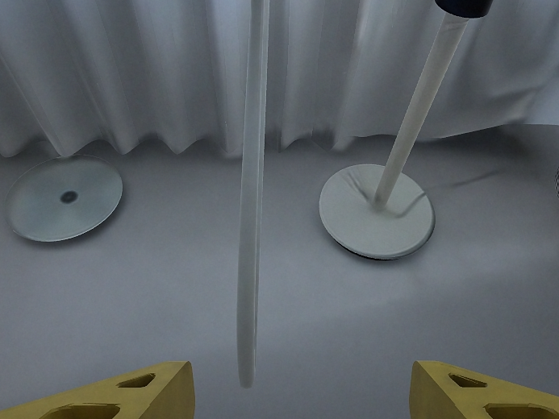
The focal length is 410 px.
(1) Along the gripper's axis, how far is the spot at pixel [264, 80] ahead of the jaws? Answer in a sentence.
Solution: The approach-axis offset between the TCP and the spot at pixel [264, 80] is 9.6 in.
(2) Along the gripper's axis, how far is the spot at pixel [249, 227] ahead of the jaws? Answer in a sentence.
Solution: The approach-axis offset between the TCP and the spot at pixel [249, 227] is 2.6 in.
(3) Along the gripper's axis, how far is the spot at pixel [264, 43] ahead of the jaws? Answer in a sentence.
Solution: The approach-axis offset between the TCP and the spot at pixel [264, 43] is 11.2 in.
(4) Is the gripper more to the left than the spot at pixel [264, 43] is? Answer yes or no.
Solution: no
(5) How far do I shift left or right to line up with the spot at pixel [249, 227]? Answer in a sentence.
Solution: Relative to the jaws, the side-to-side position of the spot at pixel [249, 227] is 0.7 in to the left.
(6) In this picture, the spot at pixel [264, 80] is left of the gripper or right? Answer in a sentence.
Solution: Measured against the claw, the spot at pixel [264, 80] lies left.
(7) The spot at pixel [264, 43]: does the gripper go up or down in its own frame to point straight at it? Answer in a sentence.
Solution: In the tool frame, the vertical direction toward the spot at pixel [264, 43] is up.
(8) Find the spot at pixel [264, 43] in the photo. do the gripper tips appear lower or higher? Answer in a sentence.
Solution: The gripper tips are lower in the photo.
